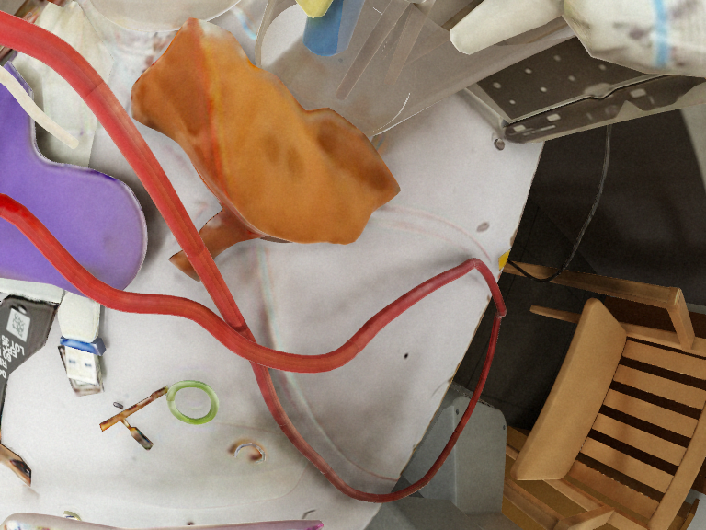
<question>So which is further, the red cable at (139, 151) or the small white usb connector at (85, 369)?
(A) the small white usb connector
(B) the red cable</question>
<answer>A</answer>
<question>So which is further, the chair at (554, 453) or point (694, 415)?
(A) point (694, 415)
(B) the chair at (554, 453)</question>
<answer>A</answer>
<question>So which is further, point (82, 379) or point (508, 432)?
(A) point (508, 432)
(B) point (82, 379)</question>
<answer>A</answer>
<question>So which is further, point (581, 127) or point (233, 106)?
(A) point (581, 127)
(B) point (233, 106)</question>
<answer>A</answer>
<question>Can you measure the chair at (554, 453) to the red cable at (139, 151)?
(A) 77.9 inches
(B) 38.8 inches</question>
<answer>B</answer>
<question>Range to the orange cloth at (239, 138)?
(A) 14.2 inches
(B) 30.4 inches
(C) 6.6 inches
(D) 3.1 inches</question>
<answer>D</answer>
